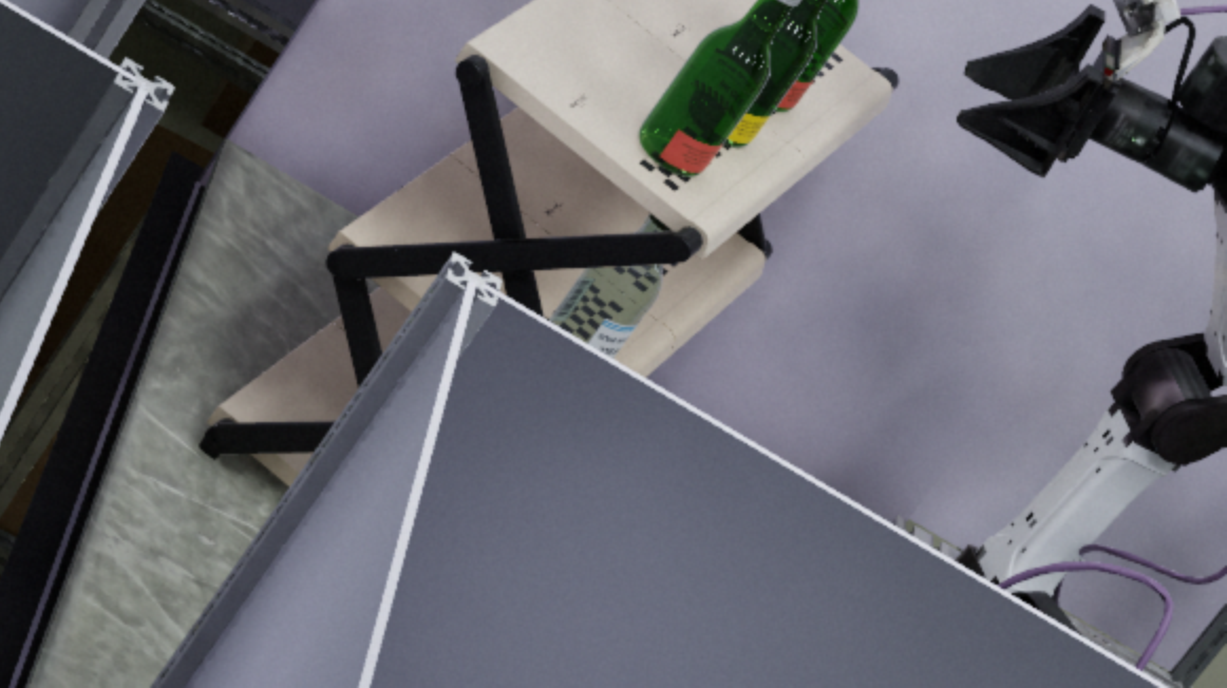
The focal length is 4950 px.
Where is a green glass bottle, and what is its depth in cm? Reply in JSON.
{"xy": [695, 98], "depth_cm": 389.0}
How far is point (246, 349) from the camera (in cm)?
425.0
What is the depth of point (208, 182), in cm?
445.7
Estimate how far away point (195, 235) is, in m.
4.354
